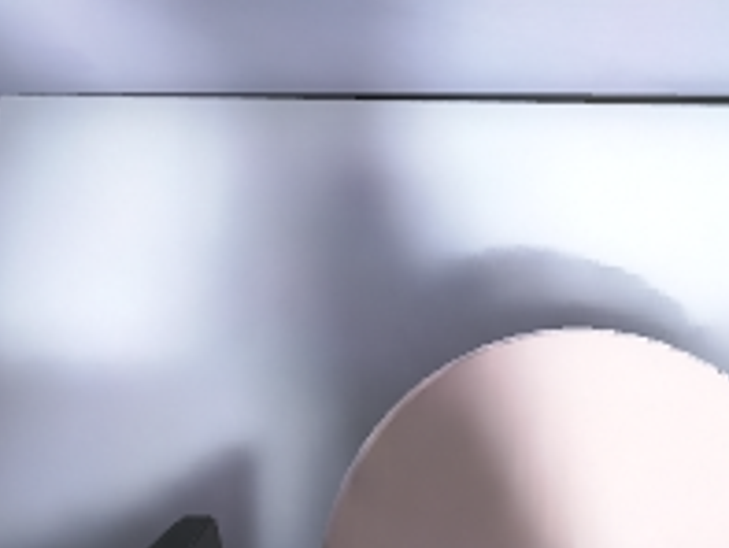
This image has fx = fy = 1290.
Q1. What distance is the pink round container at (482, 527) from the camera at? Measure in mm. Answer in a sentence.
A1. From the lens, the pink round container at (482, 527) is about 122 millimetres away.

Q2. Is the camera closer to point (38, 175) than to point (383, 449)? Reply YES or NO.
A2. NO

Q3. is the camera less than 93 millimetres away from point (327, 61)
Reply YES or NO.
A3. NO

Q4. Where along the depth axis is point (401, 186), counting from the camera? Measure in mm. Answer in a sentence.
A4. Measured from the camera, point (401, 186) is 165 millimetres away.

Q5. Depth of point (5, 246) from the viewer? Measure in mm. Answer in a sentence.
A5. The distance from the camera to point (5, 246) comes out to 168 millimetres.

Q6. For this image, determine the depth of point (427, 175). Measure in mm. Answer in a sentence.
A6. From where the picture was taken, point (427, 175) is about 165 millimetres away.

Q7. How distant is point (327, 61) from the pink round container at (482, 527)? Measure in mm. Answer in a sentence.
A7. The direct distance between the pink round container at (482, 527) and point (327, 61) works out to 64 millimetres.

